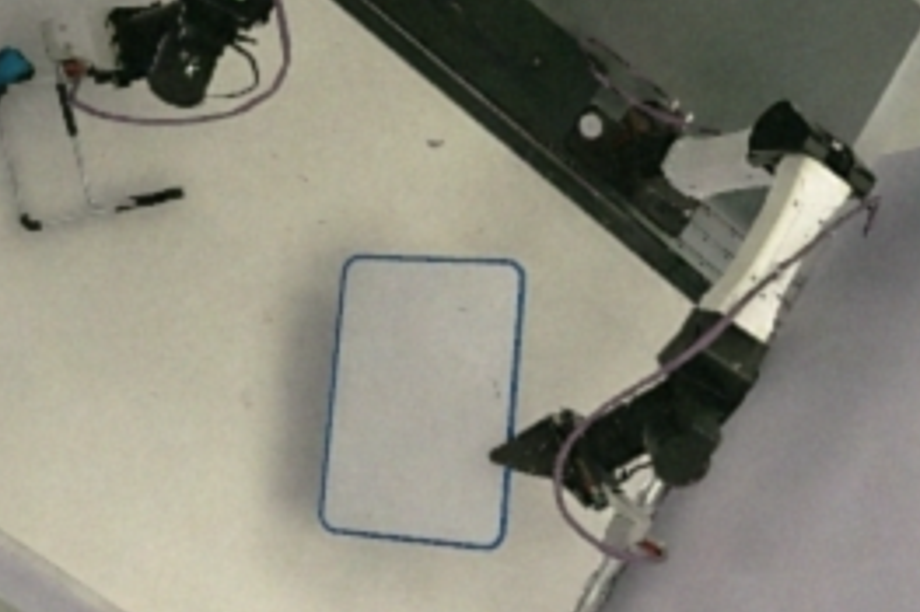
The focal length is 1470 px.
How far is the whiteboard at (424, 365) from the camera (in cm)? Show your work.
Real span ≈ 30.1 cm
Edge pixels: (410, 541), (433, 256)
Apparent span = √((433 − 410)² + (541 − 256)²) = 286 px
Depth = focal length × real span ÷ apparent span = 1470 × 30.1 ÷ 286 = 154.7 cm
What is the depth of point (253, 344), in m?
1.670
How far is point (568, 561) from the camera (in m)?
1.811
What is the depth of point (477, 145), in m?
1.802
